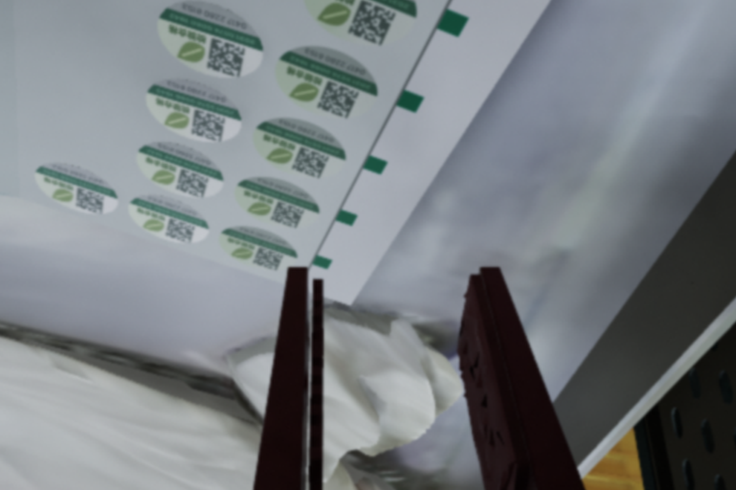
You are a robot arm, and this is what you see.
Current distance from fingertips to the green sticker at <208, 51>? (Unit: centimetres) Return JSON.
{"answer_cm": 6.9}
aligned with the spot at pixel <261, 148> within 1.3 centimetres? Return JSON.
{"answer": false}
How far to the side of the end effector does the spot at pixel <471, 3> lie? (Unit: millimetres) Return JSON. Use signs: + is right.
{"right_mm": 15}
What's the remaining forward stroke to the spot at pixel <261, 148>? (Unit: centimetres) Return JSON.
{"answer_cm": 4.8}
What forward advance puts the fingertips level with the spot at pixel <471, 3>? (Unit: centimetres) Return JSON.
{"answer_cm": 3.4}
